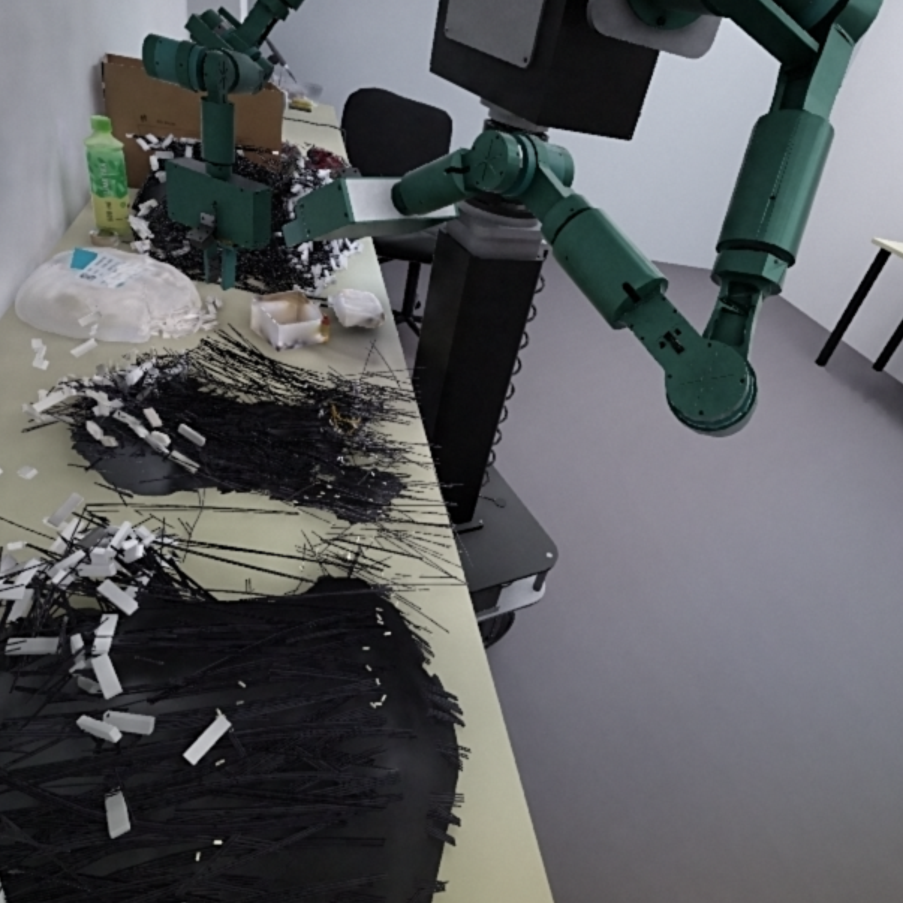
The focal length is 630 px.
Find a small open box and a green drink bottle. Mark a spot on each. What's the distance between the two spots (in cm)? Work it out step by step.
Small open box: pixel (285, 318), depth ≈ 112.4 cm
Green drink bottle: pixel (113, 160), depth ≈ 117.3 cm
Offset in the image plane ≈ 45.2 cm
Depth offset = 117.3 - 112.4 = 4.9 cm
Total distance = sqrt(offset in the image plane^2 + depth offset^2) = sqrt(45.2^2 + 4.9^2) = 45.5 cm
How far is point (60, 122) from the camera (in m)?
1.17
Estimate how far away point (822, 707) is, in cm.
165.5
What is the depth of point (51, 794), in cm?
39.5
